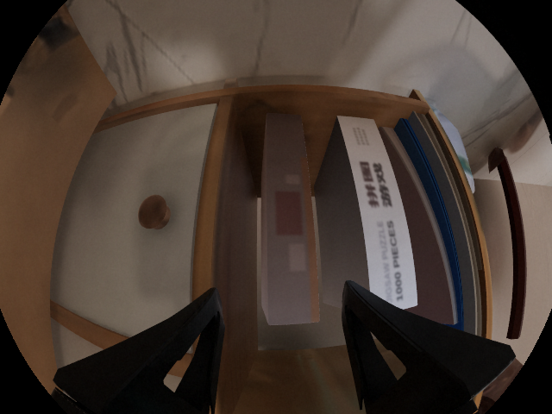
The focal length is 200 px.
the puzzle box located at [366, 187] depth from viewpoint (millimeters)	177
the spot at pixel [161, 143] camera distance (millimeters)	168
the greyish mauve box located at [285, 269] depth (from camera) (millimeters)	150
